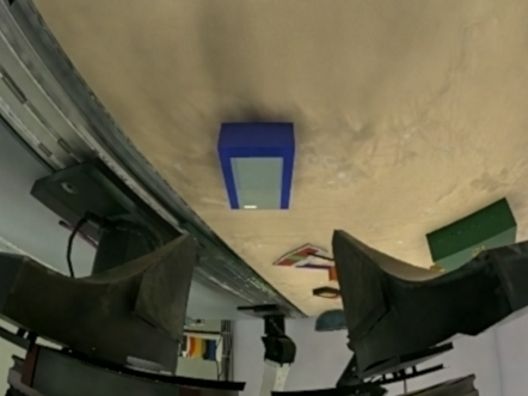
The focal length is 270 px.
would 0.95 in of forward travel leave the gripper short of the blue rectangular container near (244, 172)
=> Yes
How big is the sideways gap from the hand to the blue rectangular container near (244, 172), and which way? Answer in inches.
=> I'd say 0.5 in to the left.
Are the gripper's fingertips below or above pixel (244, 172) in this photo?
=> The gripper's fingertips appear below pixel (244, 172) in the photo.
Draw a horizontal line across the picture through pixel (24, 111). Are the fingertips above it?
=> No.
